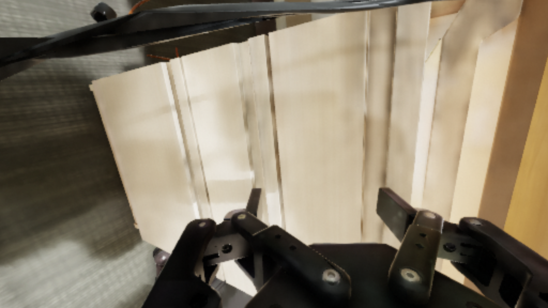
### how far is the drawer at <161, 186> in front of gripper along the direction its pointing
The along-axis distance from the fingertips to the drawer at <161, 186> works out to 22.7 cm.

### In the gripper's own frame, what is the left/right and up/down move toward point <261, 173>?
In the gripper's own frame, pointing the fingers straight at point <261, 173> calls for a shift of 5.5 cm left and 2.3 cm down.

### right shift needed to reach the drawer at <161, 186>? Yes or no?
No

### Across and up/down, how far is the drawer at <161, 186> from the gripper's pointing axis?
In the gripper's own frame, pointing the fingers straight at the drawer at <161, 186> calls for a shift of 26.6 cm left and 9.3 cm down.

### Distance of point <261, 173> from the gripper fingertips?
From the fingertips, the distance to point <261, 173> comes to 12.3 cm.

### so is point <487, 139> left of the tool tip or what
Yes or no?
No

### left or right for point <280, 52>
With the gripper as reference, point <280, 52> sits to the left.

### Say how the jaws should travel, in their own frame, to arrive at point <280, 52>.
In the end effector's own frame, reaching point <280, 52> takes a move of 2.9 cm left, 11.7 cm up and 7.7 cm forward.

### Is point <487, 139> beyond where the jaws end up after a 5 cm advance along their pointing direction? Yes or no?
No

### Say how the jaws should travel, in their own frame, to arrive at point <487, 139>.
The fingertips will meet point <487, 139> after a gripper-frame move of 14.6 cm right, 4.0 cm up and 1.9 cm forward.

